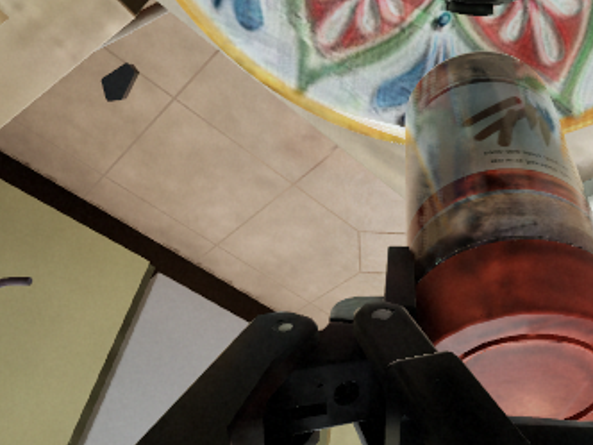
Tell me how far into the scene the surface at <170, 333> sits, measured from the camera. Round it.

1.7 meters.

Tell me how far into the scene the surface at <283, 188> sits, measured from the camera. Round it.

1.6 meters.

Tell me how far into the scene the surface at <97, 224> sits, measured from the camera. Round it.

1.8 meters.

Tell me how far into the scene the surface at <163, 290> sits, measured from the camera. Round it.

1.8 meters.

